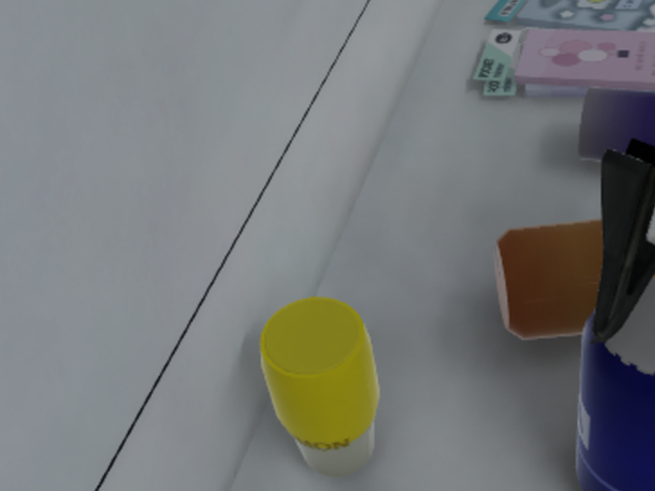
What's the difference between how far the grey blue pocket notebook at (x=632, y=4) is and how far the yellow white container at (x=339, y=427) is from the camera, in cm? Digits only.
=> 32.6
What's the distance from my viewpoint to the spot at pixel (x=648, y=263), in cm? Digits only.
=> 36.9
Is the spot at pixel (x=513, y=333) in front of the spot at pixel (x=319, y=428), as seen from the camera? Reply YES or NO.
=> NO
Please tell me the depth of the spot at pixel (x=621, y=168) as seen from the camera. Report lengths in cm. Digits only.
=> 33.5
